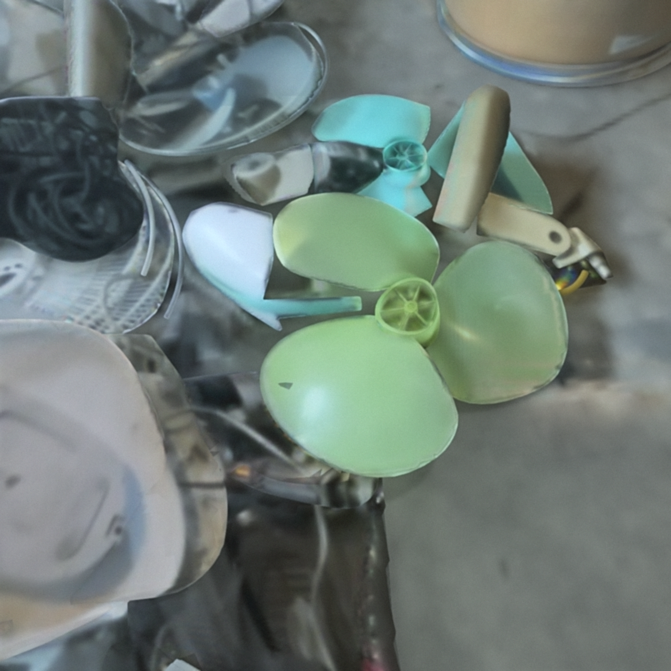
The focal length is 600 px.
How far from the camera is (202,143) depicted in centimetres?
85.3

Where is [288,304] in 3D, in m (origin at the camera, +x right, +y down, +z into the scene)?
(-0.054, -0.035, 0.687)

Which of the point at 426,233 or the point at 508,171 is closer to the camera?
the point at 426,233

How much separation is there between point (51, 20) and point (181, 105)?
22.5 centimetres

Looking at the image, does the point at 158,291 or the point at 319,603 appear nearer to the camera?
the point at 319,603

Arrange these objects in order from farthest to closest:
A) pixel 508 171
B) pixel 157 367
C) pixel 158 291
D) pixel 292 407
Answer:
pixel 508 171
pixel 158 291
pixel 157 367
pixel 292 407

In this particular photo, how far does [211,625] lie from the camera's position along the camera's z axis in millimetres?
550

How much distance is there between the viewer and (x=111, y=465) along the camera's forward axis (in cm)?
55.8

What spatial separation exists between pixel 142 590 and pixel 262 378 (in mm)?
238

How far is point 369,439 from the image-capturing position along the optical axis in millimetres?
579

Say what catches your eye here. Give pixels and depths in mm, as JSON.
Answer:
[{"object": "green fan blade", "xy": [354, 383], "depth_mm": 626}]

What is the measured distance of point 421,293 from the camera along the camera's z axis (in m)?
0.675

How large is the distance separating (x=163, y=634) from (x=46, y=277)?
1.474 ft

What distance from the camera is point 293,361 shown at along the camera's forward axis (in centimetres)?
67.5

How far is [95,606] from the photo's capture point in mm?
524

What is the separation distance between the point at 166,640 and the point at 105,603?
0.063 m

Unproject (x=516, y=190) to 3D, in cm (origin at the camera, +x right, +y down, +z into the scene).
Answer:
(23.5, -18.9, 78.5)

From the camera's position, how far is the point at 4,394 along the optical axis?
49.7 centimetres
